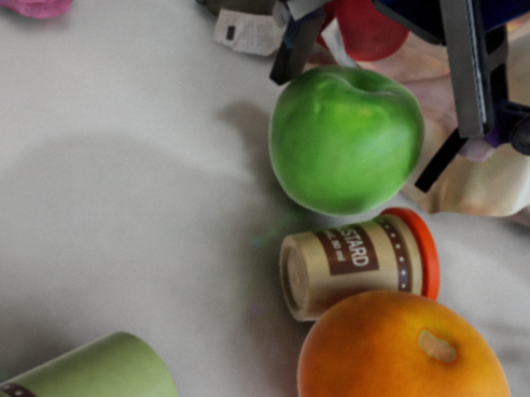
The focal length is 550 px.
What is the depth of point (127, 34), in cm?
35.0
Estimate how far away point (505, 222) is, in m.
0.34
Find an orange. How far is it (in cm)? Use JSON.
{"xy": [409, 390], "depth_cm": 16.8}
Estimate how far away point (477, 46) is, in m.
0.21
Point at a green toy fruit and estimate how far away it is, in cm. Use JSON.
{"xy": [374, 144], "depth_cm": 24.5}
